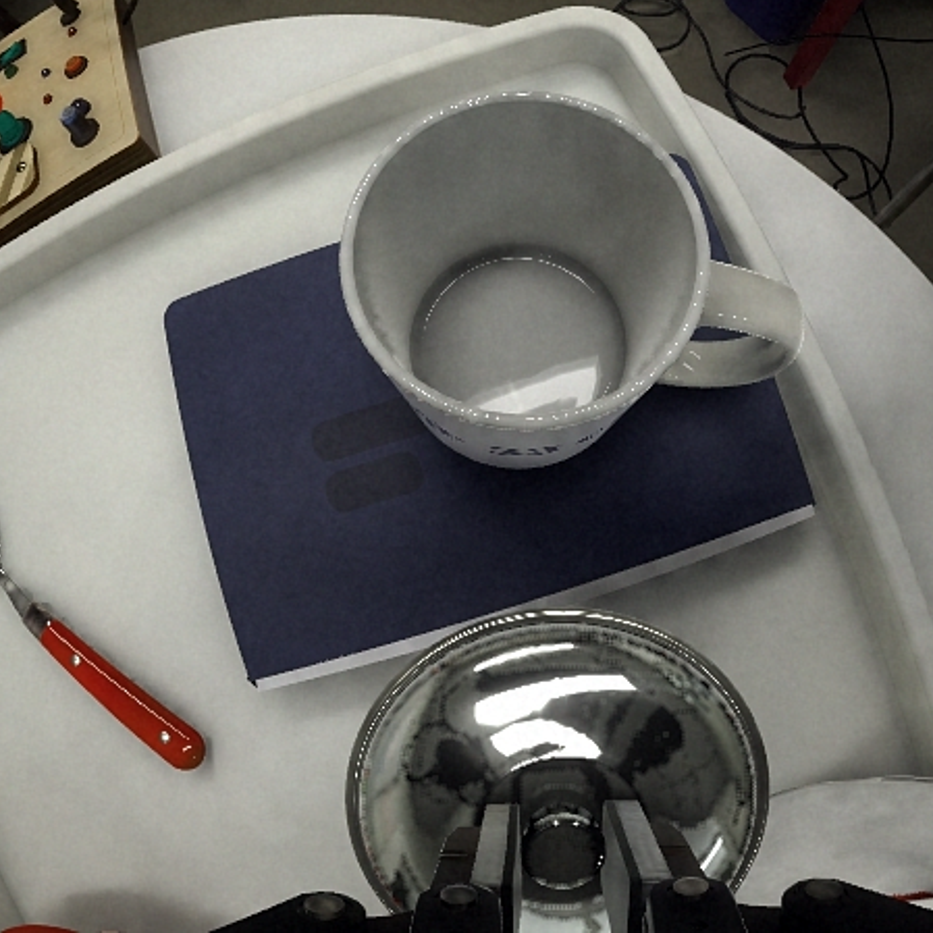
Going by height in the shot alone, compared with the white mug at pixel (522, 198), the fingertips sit lower.
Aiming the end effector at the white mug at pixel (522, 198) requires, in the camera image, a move up.
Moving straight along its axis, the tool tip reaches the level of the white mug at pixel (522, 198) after 0.055 meters.
